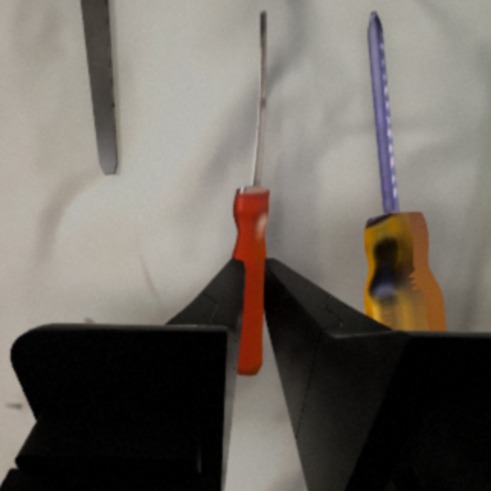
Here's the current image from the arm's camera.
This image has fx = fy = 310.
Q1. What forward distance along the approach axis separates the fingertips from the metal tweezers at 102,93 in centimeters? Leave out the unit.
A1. 3.9

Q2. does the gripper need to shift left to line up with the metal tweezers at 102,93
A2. yes

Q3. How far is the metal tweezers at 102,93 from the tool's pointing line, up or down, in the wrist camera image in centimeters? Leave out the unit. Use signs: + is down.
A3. -5.7

